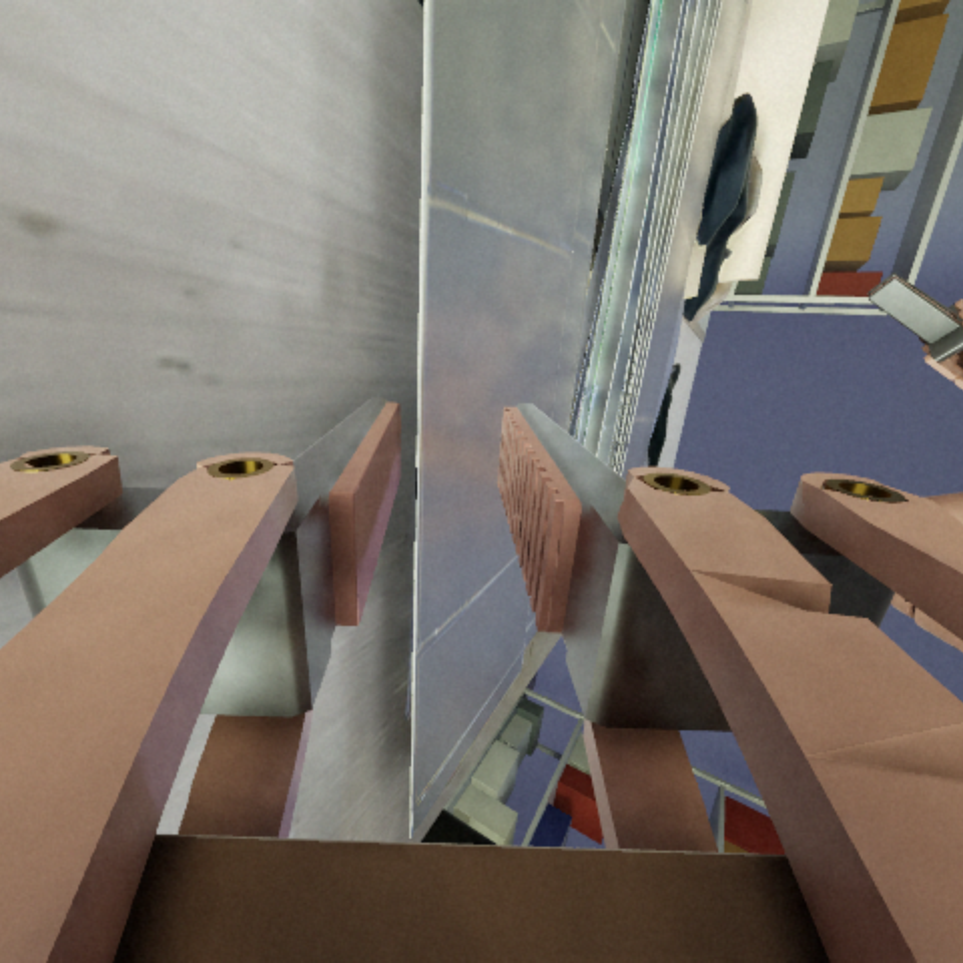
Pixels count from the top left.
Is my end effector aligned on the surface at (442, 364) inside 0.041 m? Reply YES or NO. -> YES
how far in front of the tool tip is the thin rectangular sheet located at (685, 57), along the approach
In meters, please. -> ~0.179 m
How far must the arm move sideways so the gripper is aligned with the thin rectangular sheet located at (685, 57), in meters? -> right 0.114 m
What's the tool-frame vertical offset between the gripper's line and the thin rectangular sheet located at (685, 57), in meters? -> up 0.144 m
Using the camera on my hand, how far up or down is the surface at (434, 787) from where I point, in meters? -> down 0.134 m
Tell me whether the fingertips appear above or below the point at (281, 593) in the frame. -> above
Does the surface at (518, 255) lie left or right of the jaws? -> right
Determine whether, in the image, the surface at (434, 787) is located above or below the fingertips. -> below
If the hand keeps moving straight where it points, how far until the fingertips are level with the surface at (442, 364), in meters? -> ~0.009 m
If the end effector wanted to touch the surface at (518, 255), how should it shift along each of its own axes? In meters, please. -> right 0.020 m, up 0.045 m, forward 0.043 m
